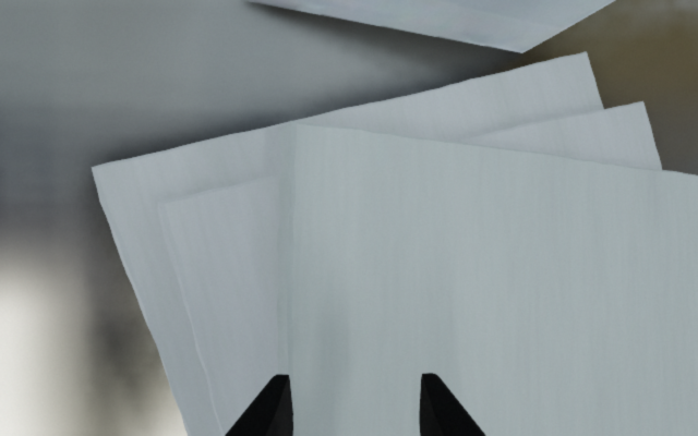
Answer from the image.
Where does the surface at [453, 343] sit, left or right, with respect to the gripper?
Right.
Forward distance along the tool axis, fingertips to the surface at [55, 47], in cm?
~8.2cm.
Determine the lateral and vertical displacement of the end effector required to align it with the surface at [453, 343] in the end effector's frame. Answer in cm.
3.0cm right, 2.1cm down.
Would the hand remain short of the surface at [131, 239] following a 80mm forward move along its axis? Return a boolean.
False
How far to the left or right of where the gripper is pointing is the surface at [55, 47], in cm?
9.2cm left.
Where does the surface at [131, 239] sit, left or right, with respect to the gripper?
Left.
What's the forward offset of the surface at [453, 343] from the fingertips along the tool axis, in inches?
~1.6in.
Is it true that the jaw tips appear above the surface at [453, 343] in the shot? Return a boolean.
False.
